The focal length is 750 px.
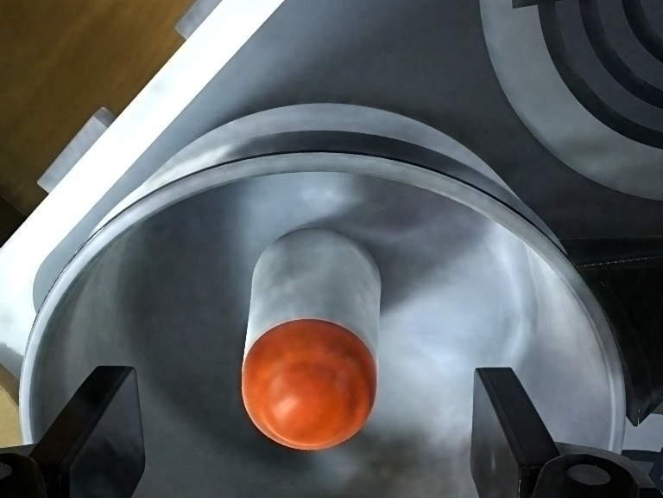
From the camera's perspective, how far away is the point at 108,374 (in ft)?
0.434

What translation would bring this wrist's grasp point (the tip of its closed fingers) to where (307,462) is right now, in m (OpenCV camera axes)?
(-0.002, 0.034, 0.081)

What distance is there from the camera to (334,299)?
165mm

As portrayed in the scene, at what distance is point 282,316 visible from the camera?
159 mm

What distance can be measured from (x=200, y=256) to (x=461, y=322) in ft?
0.242

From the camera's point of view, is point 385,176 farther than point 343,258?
No

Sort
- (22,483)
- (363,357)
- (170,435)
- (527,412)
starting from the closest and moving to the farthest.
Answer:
(22,483), (527,412), (363,357), (170,435)

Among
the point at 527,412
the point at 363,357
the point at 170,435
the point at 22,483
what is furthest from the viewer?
the point at 170,435

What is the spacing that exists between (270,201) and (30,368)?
0.073 meters

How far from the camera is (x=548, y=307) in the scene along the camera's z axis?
187 mm

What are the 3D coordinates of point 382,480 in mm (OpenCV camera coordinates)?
(15, 69, 224)

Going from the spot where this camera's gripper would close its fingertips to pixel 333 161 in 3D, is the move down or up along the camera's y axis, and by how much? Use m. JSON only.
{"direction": "up", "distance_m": 0.045}

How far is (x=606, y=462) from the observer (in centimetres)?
9.9

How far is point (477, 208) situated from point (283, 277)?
57mm

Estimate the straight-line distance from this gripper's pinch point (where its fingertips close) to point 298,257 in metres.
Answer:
0.045

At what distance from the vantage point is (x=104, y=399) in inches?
4.85

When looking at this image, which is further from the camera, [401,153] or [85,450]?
[401,153]

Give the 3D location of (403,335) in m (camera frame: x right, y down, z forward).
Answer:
(0.020, 0.024, 0.211)

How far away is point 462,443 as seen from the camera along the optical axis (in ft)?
0.717

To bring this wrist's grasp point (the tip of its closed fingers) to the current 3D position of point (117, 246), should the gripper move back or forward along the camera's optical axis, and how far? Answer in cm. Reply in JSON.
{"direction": "forward", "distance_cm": 3.2}

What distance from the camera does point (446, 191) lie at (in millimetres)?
133

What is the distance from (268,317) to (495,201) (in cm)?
5.6

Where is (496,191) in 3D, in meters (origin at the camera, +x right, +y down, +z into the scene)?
(0.031, -0.011, 0.140)

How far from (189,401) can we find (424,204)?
0.295ft

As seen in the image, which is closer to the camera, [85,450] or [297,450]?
[85,450]

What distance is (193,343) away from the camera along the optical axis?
21.3cm

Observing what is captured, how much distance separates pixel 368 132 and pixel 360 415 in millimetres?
58
